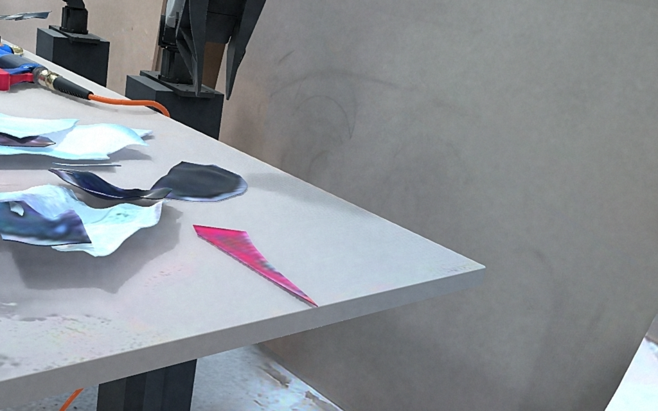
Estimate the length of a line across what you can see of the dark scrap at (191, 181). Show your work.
Physical size ≈ 9.5 cm
Endpoints: (160, 178), (247, 187)
Size in pixels = √((247 − 160)² + (187 − 178)²) = 87 px
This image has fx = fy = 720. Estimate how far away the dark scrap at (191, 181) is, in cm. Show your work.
Distance = focal length × physical size ÷ size in pixels = 720 × 9.5 ÷ 87 = 78.6 cm
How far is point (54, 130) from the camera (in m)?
0.841
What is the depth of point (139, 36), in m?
2.626
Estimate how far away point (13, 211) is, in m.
0.550
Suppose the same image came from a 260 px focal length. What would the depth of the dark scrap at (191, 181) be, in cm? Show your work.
Distance = focal length × physical size ÷ size in pixels = 260 × 9.5 ÷ 87 = 28.4 cm
